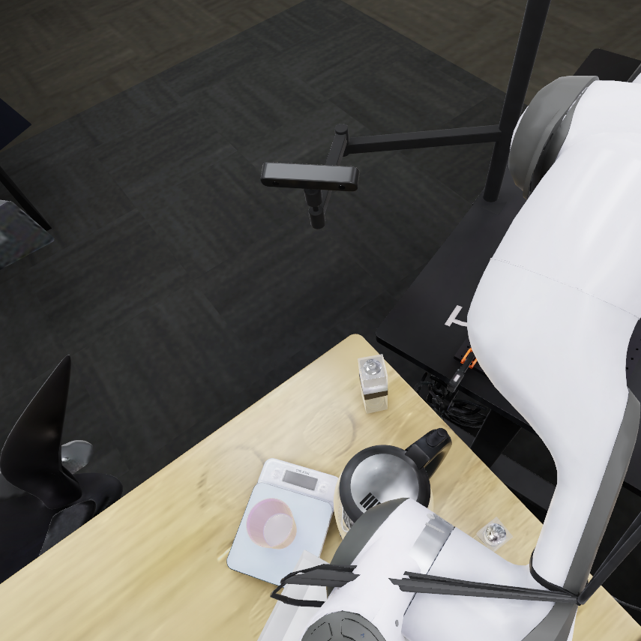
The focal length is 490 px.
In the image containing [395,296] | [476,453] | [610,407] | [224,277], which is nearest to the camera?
[610,407]

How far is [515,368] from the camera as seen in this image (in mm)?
330

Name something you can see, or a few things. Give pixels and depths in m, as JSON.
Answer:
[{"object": "pink translucent cup", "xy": [282, 528], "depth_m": 0.821}, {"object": "tall clear container", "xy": [376, 372], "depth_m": 0.821}]

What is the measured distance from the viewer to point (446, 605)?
13.70 inches

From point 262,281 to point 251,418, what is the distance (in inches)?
49.47

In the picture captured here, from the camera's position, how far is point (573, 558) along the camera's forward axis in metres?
0.32

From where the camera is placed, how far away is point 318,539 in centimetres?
80.7

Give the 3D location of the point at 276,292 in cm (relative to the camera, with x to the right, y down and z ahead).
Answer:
(-19.1, -11.7, 212.3)

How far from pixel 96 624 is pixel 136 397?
3.918ft

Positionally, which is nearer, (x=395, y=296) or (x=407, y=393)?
(x=407, y=393)

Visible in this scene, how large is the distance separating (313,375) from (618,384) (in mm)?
720

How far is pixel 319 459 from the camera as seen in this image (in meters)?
0.91

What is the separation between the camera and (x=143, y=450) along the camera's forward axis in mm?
1802

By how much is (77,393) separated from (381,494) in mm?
1706

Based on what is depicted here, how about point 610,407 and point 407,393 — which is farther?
point 407,393

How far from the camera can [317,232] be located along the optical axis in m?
2.28

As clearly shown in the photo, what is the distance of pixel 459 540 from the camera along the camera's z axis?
383 mm

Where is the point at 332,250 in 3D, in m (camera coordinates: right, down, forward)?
(0.054, -0.314, 2.215)
